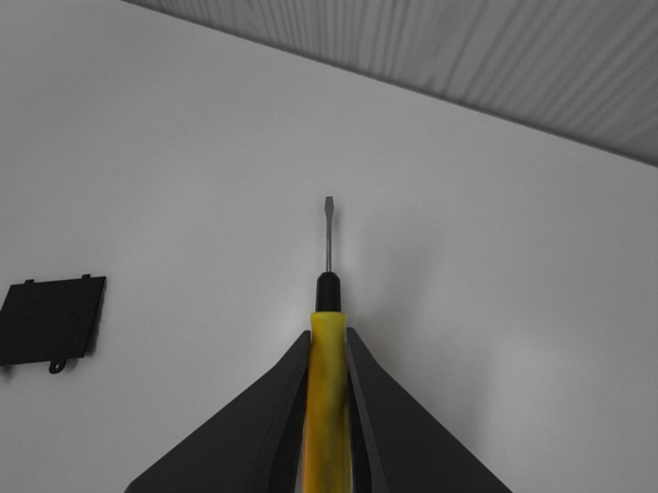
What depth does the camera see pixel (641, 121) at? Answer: The depth is 147 mm.
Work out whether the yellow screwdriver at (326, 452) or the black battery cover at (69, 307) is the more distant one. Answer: I think the black battery cover.
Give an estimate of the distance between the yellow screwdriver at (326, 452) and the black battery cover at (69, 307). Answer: My estimate is 166 mm.
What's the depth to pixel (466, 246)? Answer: 148 mm, roughly.
